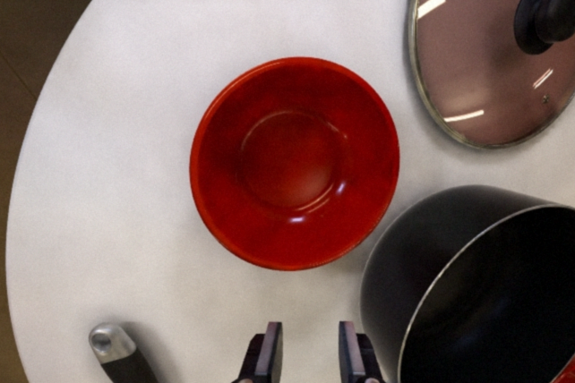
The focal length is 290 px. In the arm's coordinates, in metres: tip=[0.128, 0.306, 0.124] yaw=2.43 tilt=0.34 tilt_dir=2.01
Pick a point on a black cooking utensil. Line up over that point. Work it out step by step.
Black cooking utensil: pixel (134, 365)
Going straight down, the gripper lands at: (269, 236)
Error right in the image ≈ -0.121 m
Error up in the image ≈ -0.106 m
Image right, in the arm's axes = (cos(yaw), sin(yaw)) = (cos(2.43), sin(2.43)) = (-0.757, 0.653)
Image up, in the arm's axes = (-sin(yaw), cos(yaw)) = (-0.653, -0.757)
Move = error right × image right + error up × image up = -0.121 × (-0.757, 0.653) + (-0.106) × (-0.653, -0.757) = (0.161, 0.001) m
Target = tip + move = (0.128, 0.306) + (0.161, 0.001) = (0.289, 0.307) m
Length of the move = √(0.161² + 0.001²) = 0.161 m
Lined up already (within 0.02 m)? 0.161 ≥ 0.02, so no
